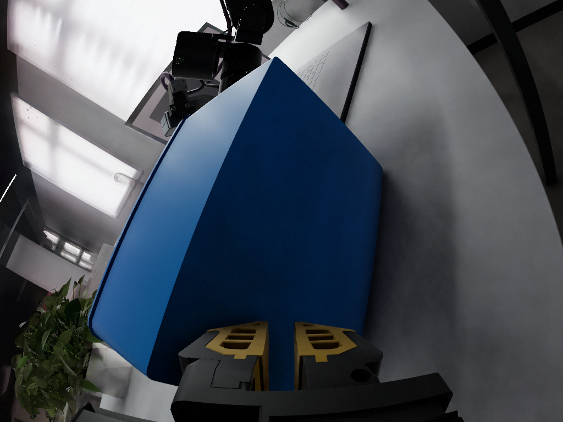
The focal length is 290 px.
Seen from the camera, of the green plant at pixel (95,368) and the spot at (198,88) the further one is the green plant at pixel (95,368).
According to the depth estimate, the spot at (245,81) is 21 centimeters from the camera.
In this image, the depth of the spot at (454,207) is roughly 20 centimeters.
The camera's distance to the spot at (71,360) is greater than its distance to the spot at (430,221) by 23 centimeters.
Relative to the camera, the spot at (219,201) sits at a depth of 14 centimeters.
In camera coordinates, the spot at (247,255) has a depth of 15 centimeters.
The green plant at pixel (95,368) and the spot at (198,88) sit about 69 centimeters from each other.
